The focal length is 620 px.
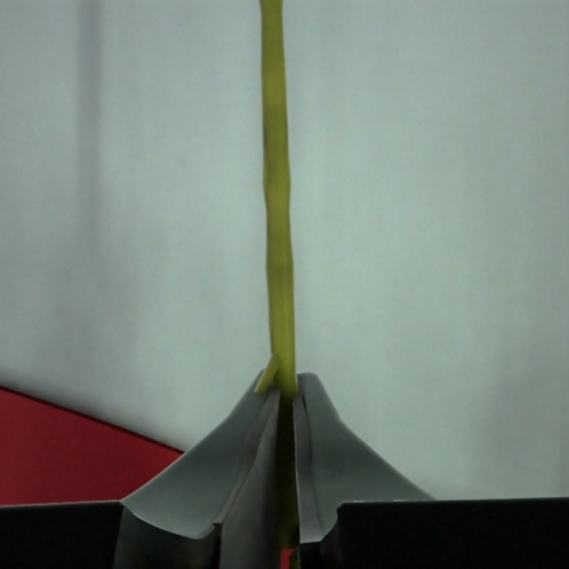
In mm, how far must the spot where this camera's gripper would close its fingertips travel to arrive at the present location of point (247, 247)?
72

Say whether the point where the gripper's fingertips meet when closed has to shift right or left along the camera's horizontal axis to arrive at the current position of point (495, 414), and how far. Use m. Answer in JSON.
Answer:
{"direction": "right", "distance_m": 0.072}

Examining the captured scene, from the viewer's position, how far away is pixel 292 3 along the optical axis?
0.195 meters

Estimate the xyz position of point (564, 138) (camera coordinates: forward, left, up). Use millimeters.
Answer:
(198, -90, 47)

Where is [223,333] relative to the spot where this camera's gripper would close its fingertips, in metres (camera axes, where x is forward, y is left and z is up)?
(0.068, 0.022, 0.003)

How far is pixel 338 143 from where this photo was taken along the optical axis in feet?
0.660

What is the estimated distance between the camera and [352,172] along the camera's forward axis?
0.202m

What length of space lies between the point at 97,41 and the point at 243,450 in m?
0.157

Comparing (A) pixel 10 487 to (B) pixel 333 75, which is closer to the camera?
(B) pixel 333 75

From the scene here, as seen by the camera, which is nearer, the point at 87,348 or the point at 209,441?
the point at 209,441

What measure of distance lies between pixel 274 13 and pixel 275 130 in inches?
0.94

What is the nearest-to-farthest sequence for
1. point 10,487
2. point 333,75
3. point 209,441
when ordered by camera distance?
point 209,441 → point 333,75 → point 10,487

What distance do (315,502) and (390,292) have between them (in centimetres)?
13.7

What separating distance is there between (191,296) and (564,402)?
13.2 centimetres

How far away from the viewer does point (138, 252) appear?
0.209 metres

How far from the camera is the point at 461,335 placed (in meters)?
0.209

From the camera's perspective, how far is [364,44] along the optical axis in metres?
0.196

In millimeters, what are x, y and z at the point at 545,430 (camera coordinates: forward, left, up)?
(212, -90, -50)

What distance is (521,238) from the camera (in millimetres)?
203

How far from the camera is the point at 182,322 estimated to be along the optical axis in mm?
212

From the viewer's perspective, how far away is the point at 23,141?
0.672 ft

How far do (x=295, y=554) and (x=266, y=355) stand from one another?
0.091m

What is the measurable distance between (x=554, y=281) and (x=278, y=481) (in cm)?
12.6

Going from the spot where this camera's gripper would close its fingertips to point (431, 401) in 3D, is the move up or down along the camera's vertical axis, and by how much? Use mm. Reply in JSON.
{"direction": "down", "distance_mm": 21}

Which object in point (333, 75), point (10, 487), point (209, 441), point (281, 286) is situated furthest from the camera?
point (10, 487)

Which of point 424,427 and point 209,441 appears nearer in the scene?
point 209,441

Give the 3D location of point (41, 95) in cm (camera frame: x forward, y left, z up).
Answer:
(20.2, 8.0, 6.2)
